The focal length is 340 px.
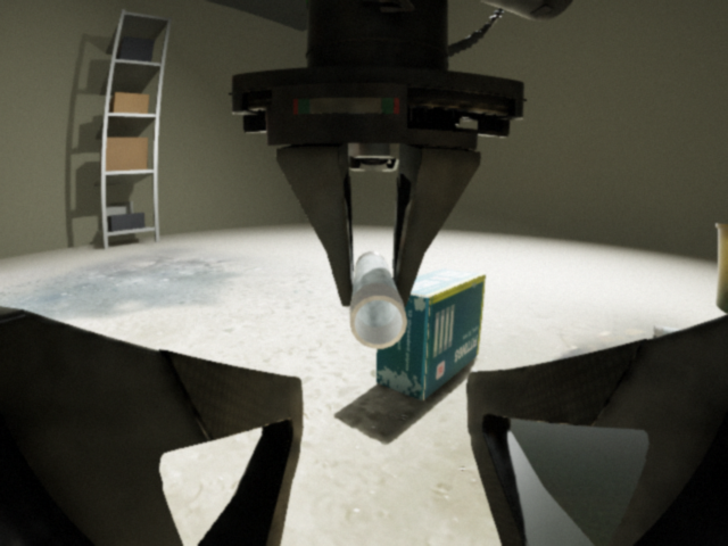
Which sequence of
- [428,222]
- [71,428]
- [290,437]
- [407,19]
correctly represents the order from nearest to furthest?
[71,428]
[290,437]
[407,19]
[428,222]

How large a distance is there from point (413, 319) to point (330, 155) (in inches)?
9.10

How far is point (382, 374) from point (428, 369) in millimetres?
56

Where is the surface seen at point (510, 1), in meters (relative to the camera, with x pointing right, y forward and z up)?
(0.071, 0.117, 0.133)

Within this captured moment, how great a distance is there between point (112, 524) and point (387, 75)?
0.380 feet

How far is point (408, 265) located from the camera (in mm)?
136

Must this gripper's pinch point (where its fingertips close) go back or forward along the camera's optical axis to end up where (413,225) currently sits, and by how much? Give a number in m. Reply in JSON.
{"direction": "forward", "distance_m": 0.039}

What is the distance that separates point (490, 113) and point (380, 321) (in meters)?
0.089

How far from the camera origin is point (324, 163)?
0.342 feet

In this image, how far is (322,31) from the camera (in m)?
0.097

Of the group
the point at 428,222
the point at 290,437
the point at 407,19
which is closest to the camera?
the point at 290,437

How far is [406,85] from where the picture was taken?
9.4cm

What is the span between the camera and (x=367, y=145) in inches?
7.86

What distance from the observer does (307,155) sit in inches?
4.04

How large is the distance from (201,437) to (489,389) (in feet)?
0.188

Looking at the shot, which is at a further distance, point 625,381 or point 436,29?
point 436,29

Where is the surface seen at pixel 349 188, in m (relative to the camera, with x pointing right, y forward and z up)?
(-0.007, 0.159, 0.041)

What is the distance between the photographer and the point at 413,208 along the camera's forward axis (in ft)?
0.382

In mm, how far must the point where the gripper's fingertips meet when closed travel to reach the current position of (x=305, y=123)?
85

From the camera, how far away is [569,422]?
38mm

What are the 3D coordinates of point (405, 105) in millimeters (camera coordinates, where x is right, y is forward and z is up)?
(13, 96, 52)

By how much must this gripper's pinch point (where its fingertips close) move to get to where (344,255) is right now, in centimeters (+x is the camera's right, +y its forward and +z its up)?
(-1.4, 4.9, 3.9)

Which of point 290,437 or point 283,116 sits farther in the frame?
point 283,116

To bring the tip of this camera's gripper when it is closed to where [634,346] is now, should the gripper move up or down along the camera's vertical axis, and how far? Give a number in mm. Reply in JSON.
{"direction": "up", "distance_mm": 25}

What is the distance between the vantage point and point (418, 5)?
8.9cm

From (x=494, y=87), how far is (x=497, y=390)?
0.092 meters

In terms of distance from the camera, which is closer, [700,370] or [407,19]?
[700,370]
